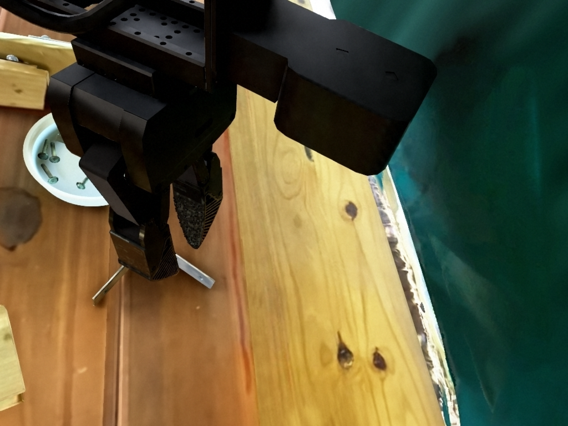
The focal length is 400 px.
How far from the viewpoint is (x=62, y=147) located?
0.359 metres

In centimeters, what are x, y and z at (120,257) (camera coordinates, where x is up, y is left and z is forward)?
(-2.9, 11.0, 26.6)

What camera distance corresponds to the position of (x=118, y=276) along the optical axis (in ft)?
1.036

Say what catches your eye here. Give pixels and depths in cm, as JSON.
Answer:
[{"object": "metal angle bracket", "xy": [190, 271], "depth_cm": 34.0}]

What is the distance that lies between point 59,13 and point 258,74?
0.308 feet

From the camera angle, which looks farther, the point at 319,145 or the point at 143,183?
the point at 143,183

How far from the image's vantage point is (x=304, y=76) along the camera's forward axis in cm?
13.0

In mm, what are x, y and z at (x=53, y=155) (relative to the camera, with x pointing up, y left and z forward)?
(50, 200, 346)

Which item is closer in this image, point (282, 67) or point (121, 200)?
point (282, 67)

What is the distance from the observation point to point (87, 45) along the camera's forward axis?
170mm

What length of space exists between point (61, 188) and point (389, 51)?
0.301m

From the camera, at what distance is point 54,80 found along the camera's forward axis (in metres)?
0.179

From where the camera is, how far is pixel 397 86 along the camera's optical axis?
0.137m

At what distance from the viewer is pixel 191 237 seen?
12.83 inches

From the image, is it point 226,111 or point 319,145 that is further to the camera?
point 226,111

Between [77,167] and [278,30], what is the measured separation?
280 millimetres

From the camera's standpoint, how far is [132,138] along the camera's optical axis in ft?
0.567

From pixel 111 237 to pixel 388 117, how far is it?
0.193 metres
